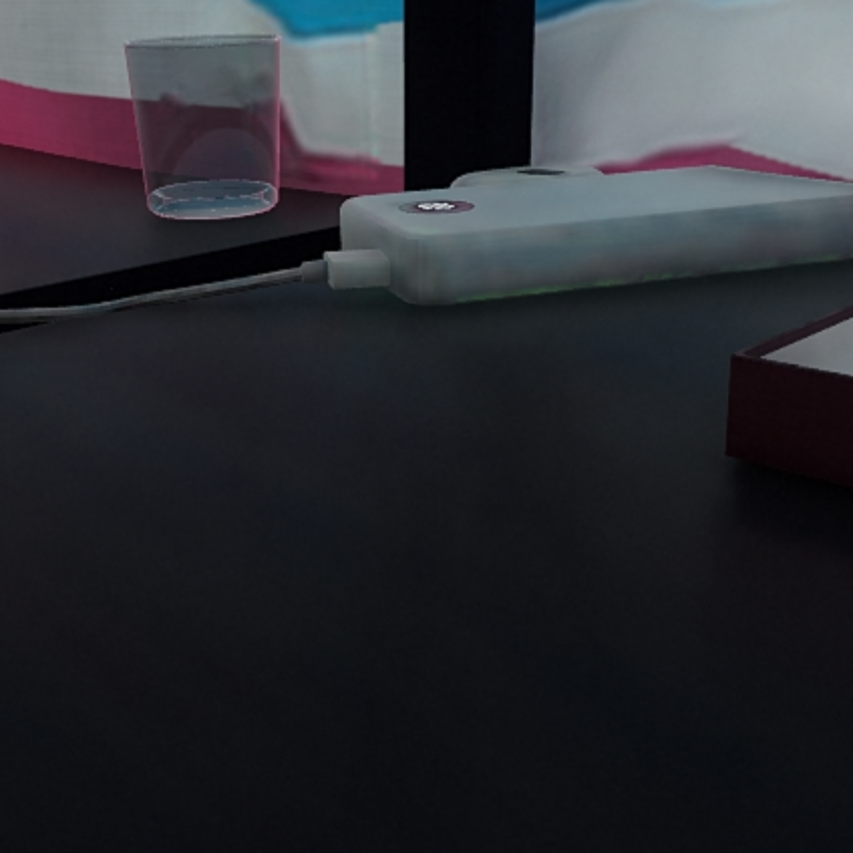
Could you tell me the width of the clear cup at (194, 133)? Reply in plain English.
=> About 0.055 metres.
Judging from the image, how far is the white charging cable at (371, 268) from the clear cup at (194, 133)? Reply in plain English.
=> It comes to 0.181 metres.
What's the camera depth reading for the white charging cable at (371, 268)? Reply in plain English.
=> Depth: 0.365 metres.
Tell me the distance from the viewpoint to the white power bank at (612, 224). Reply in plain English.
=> It's roughly 0.367 metres from the lens.
